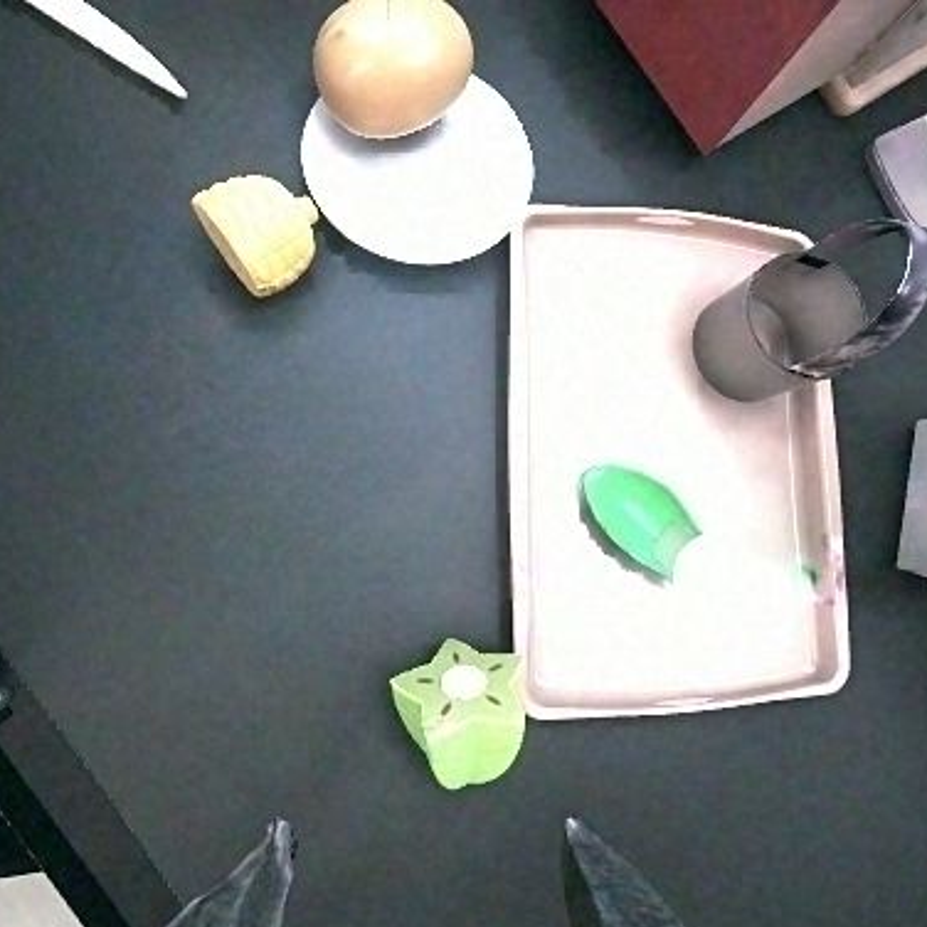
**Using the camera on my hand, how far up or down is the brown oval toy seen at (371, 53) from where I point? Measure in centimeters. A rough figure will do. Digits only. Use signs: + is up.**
22

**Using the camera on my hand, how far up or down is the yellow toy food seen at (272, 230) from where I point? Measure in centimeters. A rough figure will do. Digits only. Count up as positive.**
16

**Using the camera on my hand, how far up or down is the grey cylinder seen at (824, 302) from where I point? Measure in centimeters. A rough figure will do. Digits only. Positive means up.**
14

